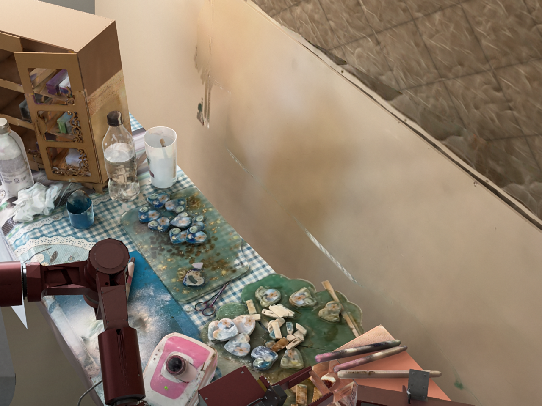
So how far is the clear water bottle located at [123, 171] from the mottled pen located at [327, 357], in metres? I get 0.74 m.
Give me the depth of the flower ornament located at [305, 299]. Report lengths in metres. 1.48 m.
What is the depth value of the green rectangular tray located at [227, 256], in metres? It's 1.57 m away.
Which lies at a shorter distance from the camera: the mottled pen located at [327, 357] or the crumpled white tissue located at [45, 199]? Should be the mottled pen.
